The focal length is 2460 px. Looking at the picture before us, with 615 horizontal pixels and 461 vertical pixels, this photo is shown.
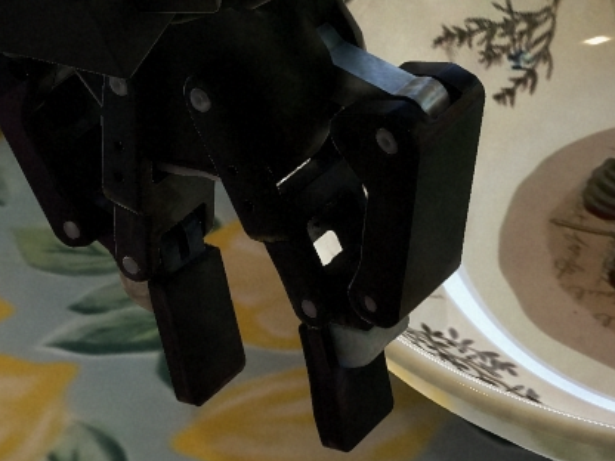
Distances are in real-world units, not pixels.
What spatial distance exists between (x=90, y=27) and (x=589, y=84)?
0.527m

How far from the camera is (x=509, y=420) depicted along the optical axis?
0.718 meters

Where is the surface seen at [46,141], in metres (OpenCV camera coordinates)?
(-0.064, -0.022, 0.605)

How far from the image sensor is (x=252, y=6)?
428mm

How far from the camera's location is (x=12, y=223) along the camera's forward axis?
35.70 inches

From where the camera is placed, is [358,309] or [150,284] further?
[150,284]

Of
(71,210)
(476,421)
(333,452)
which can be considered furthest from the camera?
(333,452)

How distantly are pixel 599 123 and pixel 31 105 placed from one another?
37.1cm

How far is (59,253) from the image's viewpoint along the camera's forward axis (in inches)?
35.12

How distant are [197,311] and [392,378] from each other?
226mm

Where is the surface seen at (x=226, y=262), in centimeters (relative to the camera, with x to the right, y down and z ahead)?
(-2.9, 1.1, 88.5)

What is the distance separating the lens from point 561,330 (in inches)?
32.82

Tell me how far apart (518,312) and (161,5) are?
429 mm

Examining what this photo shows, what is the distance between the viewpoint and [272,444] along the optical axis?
0.810 metres

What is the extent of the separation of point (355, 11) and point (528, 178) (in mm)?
88

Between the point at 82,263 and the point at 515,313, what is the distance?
0.525 ft

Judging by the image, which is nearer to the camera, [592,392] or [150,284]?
[150,284]

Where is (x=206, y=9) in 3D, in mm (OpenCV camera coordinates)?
(-17, -38, 426)

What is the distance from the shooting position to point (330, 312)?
22.36 inches

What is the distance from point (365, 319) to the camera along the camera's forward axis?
56.0cm

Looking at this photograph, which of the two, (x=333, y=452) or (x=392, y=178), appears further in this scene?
(x=333, y=452)

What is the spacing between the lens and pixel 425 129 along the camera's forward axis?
1.718 ft

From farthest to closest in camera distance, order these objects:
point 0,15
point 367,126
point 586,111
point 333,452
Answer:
point 586,111 > point 333,452 > point 367,126 > point 0,15
